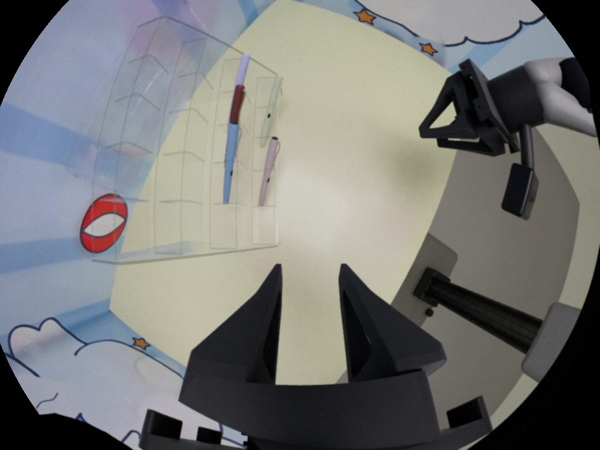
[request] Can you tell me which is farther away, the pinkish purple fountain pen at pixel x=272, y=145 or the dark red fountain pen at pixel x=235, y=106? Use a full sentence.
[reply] For the pinkish purple fountain pen at pixel x=272, y=145 versus the dark red fountain pen at pixel x=235, y=106, the deeper object is the pinkish purple fountain pen.
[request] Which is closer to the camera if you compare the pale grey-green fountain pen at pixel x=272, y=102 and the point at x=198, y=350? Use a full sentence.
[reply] Between the pale grey-green fountain pen at pixel x=272, y=102 and the point at x=198, y=350, the lens is nearest to the point at x=198, y=350.
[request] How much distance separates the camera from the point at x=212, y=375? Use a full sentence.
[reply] The camera is separated from the point at x=212, y=375 by 0.047 m.
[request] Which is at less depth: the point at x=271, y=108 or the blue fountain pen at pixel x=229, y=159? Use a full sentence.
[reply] Comparing how far the point at x=271, y=108 and the blue fountain pen at pixel x=229, y=159 are from the camera, the nearer is the blue fountain pen at pixel x=229, y=159.
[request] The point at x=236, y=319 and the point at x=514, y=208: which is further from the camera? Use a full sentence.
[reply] Between the point at x=514, y=208 and the point at x=236, y=319, the one that lies farther from the camera is the point at x=514, y=208.
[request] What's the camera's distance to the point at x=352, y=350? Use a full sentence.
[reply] In this image, the depth of the point at x=352, y=350 is roughly 0.098 m.
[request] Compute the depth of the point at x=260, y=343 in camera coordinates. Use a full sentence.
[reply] In camera coordinates, the point at x=260, y=343 has a depth of 0.065 m.
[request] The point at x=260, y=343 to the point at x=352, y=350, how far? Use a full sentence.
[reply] In the real scene, the point at x=260, y=343 and the point at x=352, y=350 are separated by 0.057 m, point to point.
